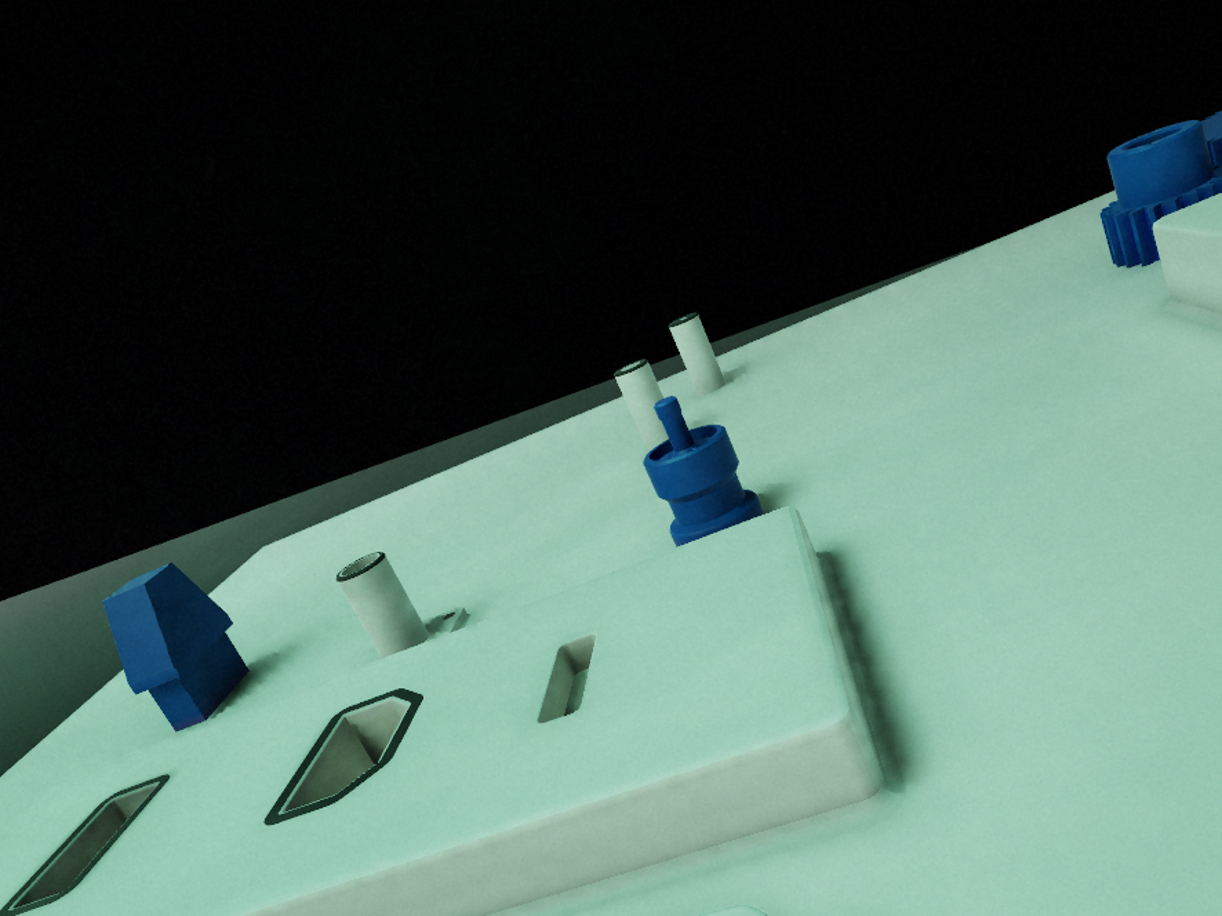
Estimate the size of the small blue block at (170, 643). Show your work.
Real span ~ 2.7 cm
Opposite edges: (117, 590), (224, 697)
Span in the image = sqrt((224 - 117)**2 + (697 - 590)**2) = 151 px
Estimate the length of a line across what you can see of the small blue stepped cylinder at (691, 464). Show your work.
Real span ~ 1.3 cm
Opposite edges: (651, 481), (733, 448)
Span in the image = sqrt((733 - 651)**2 + (481 - 448)**2) = 88 px
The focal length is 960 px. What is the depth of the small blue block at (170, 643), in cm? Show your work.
Distance from the camera = focal length * real span / span in the image = 960 * 2.7 / 151 = 17.2 cm
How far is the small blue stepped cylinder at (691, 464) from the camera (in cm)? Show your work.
Distance from the camera = focal length * real span / span in the image = 960 * 1.3 / 88 = 14.2 cm
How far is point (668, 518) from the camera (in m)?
0.162
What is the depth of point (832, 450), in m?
0.158
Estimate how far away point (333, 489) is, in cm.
40.1
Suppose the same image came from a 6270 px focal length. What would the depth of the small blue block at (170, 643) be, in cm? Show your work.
Distance from the camera = focal length * real span / span in the image = 6270 * 2.7 / 151 = 112.1 cm
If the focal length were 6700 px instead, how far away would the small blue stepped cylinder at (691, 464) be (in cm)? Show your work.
Distance from the camera = focal length * real span / span in the image = 6700 * 1.3 / 88 = 99.0 cm
